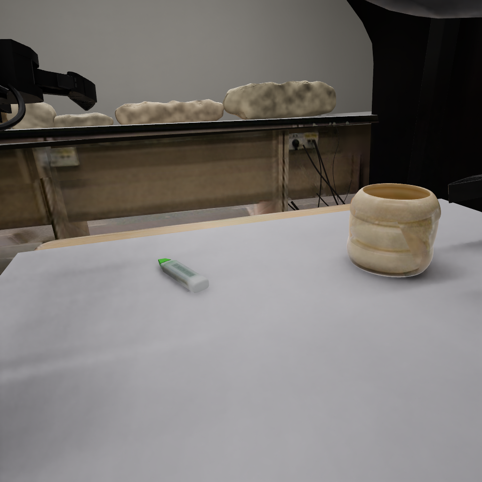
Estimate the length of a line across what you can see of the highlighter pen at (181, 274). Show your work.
Physical size ≈ 2.5 cm
Edge pixels: (177, 282), (187, 266)
Size in the image = √((187 − 177)² + (282 − 266)²) = 19 px
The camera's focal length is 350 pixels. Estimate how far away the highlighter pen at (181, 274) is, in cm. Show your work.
Distance = focal length × physical size ÷ size in the image = 350 × 2.5 ÷ 19 = 46.1 cm
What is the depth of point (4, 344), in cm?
34.3
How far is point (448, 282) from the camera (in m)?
0.419
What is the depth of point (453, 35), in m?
1.275
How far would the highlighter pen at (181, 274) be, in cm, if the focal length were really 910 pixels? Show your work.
Distance = focal length × physical size ÷ size in the image = 910 × 2.5 ÷ 19 = 119.7 cm
